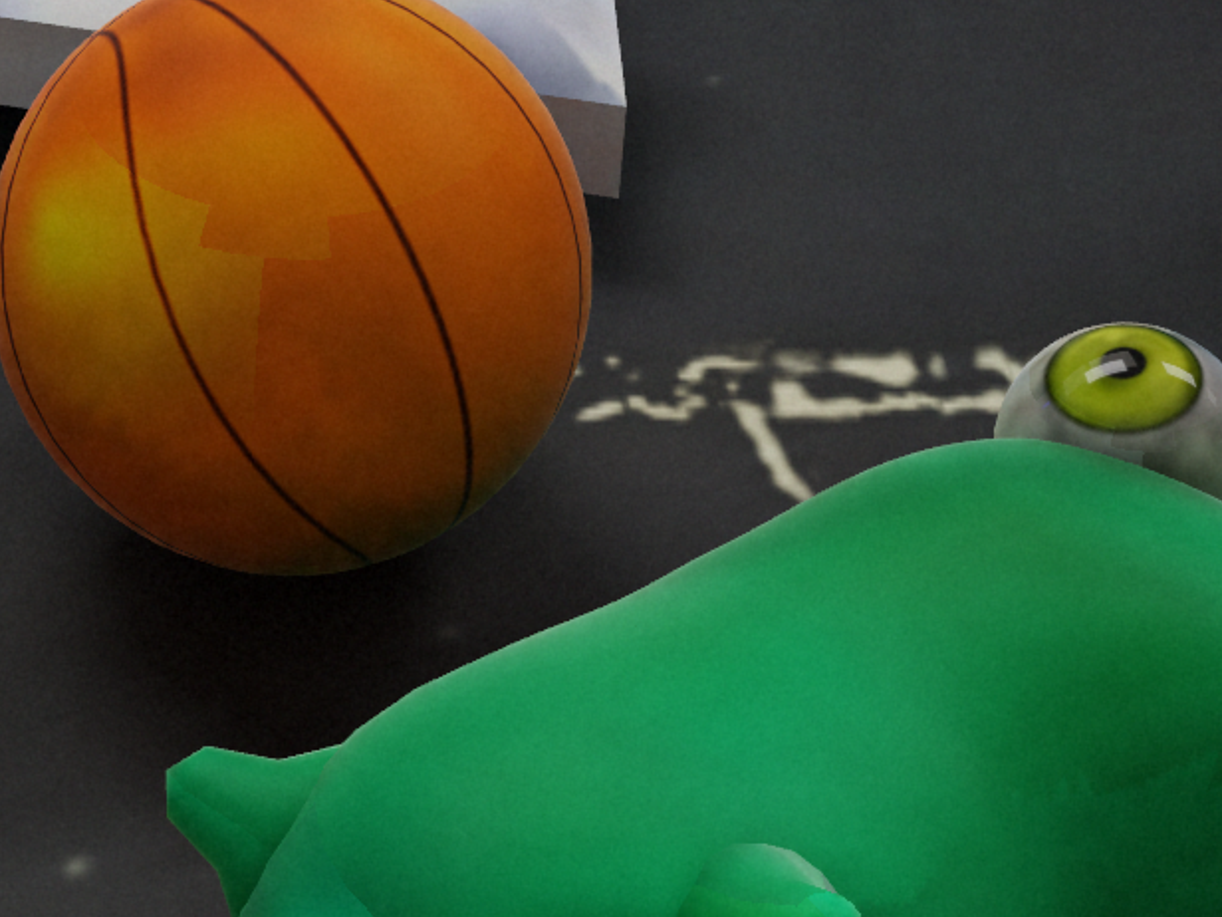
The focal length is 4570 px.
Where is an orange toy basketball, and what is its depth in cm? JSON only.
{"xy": [169, 298], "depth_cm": 44.8}
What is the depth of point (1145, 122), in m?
0.572
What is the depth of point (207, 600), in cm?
48.7
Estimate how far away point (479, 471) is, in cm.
46.7
